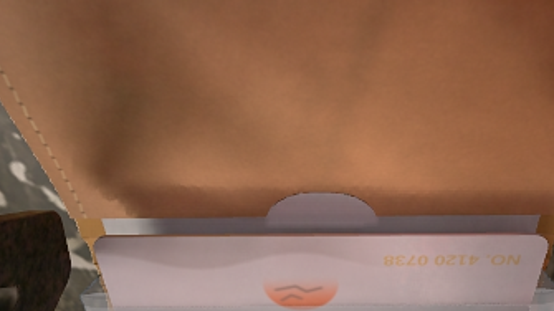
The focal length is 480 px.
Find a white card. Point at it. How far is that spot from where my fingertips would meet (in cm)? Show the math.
Where the fingertips would meet: at (328, 246), depth ≈ 8.4 cm
White card: at (200, 275), depth ≈ 9.4 cm
Ahead = object depth - fingertip depth = 9.4 - 8.4 = 1.0 cm
Right of the fingertips ≈ -2.5 cm
Down from the fingertips ≈ 0.8 cm
Total distance = √(ahead² + right² + down²) = √(1.0² + (-2.5)² + 0.8²) = 2.8 cm
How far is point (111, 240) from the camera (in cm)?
8.9
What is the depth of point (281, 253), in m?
0.09
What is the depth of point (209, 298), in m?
0.10
